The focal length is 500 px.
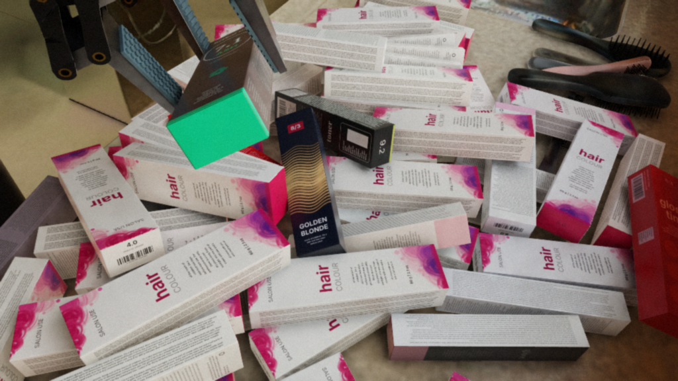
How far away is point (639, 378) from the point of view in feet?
1.418

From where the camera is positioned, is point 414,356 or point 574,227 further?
point 574,227

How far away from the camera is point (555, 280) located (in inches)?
18.12

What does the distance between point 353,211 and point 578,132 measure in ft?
0.905

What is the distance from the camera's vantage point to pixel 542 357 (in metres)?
0.431

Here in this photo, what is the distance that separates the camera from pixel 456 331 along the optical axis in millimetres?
420

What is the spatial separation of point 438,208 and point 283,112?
21.4cm

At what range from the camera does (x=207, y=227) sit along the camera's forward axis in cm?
44.1

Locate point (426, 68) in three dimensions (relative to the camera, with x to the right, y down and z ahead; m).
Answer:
(0.101, -0.141, 0.582)

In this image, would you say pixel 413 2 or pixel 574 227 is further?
pixel 413 2

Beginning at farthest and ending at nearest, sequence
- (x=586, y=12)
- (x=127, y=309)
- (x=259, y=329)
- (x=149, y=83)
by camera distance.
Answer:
(x=586, y=12) > (x=259, y=329) > (x=127, y=309) > (x=149, y=83)

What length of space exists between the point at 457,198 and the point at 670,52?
55.6 centimetres

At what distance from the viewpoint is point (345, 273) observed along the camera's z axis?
0.418 metres

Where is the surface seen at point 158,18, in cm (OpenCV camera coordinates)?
(-64.4, -61.3, 179.6)

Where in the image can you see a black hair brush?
(628,91)

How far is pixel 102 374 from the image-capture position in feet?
1.103

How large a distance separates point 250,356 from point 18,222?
249 millimetres

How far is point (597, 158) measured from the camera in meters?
0.537
